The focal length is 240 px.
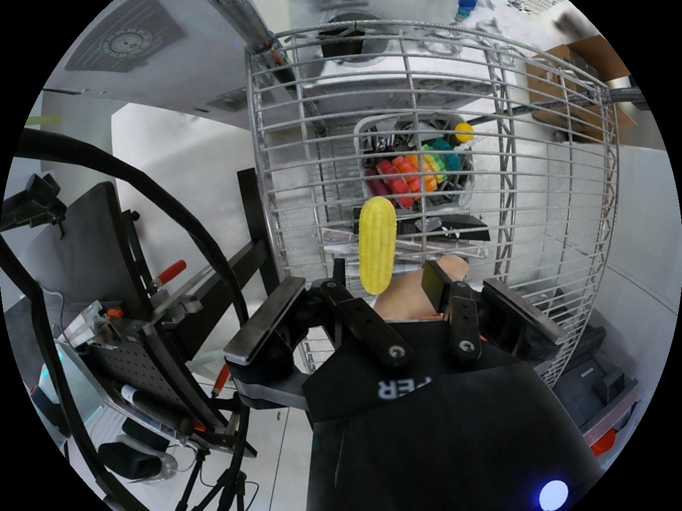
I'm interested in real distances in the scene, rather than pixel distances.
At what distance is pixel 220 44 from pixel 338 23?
14.8cm

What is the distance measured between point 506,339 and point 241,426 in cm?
14.6

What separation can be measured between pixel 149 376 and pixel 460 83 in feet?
2.799

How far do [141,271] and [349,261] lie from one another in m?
1.282

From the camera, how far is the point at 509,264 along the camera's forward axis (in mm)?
235

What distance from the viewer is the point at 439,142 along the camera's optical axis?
531 millimetres

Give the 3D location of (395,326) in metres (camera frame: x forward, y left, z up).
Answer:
(0.093, -0.022, -0.029)

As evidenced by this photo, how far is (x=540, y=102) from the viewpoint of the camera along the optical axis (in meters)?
0.288

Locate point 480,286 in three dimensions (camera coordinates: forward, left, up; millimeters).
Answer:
(703, -474, -106)

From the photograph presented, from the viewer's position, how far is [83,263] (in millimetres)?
203

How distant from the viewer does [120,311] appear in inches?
8.24

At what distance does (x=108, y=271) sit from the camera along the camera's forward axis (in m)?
0.205

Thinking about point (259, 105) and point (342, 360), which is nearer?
point (342, 360)

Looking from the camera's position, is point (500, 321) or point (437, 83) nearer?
point (500, 321)

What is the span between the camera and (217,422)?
0.313m

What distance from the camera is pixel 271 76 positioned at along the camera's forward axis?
0.303m

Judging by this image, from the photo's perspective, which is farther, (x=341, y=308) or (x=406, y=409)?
(x=341, y=308)

